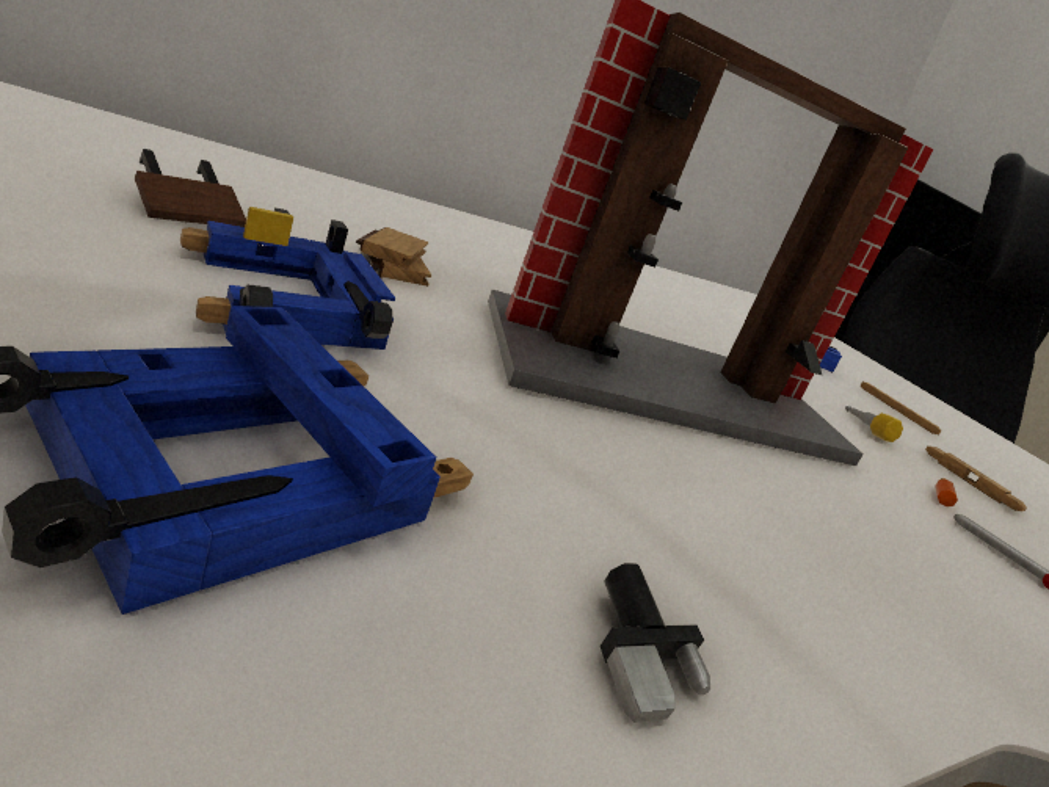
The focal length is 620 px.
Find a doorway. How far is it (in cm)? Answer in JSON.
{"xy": [548, 323], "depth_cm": 35.1}
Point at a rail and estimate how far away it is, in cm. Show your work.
Location: (261, 334)
Edge pixels: (302, 426), (352, 374)
Size in pixels = sqrt((352 - 302)**2 + (426 - 374)**2) = 72 px
Physical size ~ 2.1 cm
Distance = focal length * physical size / size in pixels = 620 * 2.1 / 72 = 18.1 cm
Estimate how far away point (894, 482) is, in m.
0.37
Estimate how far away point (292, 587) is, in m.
0.15
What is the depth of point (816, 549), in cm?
25.9
